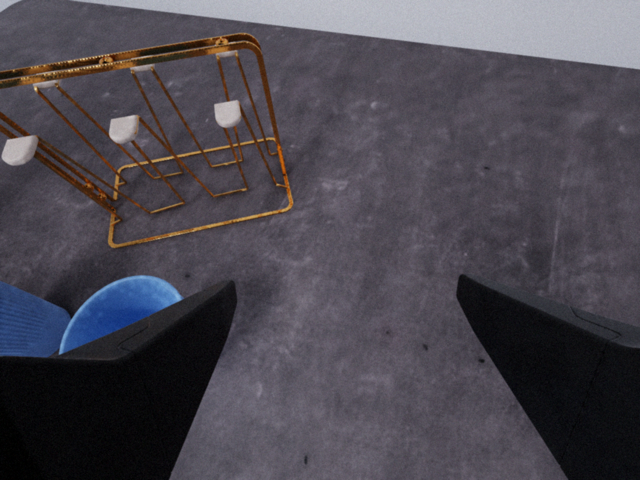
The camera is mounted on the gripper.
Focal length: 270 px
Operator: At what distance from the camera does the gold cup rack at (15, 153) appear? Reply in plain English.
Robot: Estimated at 21.5 cm.
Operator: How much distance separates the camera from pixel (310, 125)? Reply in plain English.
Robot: Estimated at 42.8 cm.
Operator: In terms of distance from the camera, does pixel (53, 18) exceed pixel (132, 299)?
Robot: Yep
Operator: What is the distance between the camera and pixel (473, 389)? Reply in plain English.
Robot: Somewhere near 26.3 cm.
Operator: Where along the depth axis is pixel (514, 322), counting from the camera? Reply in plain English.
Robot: Its depth is about 7.9 cm.
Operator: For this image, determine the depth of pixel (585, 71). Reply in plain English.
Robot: 46.8 cm or so.
